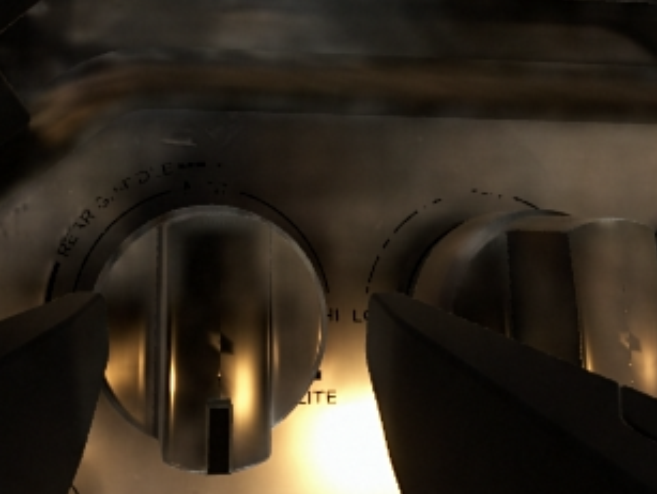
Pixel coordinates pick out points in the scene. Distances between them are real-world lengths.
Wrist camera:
[request] What's the distance between point <234, 110> and point <334, 90>?
[reply] It comes to 25 mm.
[request] Which is the closer of the two, point <563, 266> or point <234, 110>?
[reply] Going with point <563, 266>.
[request] please estimate depth for point <60, 212>
[reply] I'd say 109 mm.
[request] How distant is point <495, 35> from point <563, 266>?
[reply] ~109 mm
[request] How far is point <345, 122> from me, looking through this camera?
[reply] That's 124 mm.
[request] depth of point <495, 35>
[reply] Depth: 176 mm.
[request] How far into the scene is point <334, 90>, counting from the camera?
[reply] Approximately 128 mm.
[request] I want to know how far point <345, 122> is from point <422, 159>.
[reply] About 19 mm.
